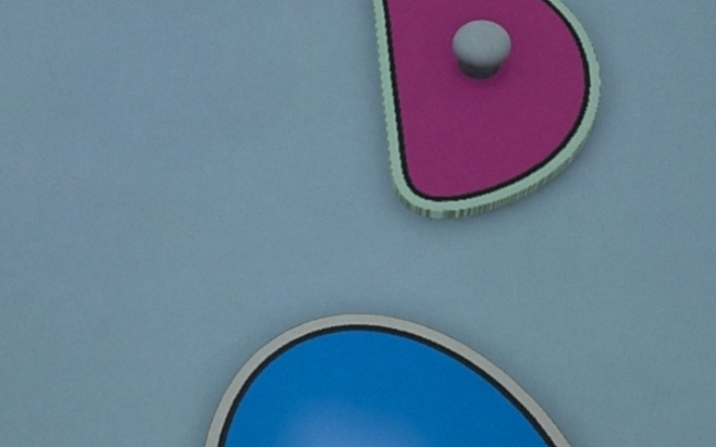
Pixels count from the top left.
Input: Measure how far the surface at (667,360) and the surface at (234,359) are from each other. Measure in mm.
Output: Best guess: 85 millimetres.
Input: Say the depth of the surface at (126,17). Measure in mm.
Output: About 195 millimetres from the camera.
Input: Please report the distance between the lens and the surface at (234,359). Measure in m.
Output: I'd say 0.144 metres.
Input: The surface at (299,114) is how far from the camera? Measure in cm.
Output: Roughly 17.6 centimetres.
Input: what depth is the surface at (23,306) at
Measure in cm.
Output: 15.3 centimetres.
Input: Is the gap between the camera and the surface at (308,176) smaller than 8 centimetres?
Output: no
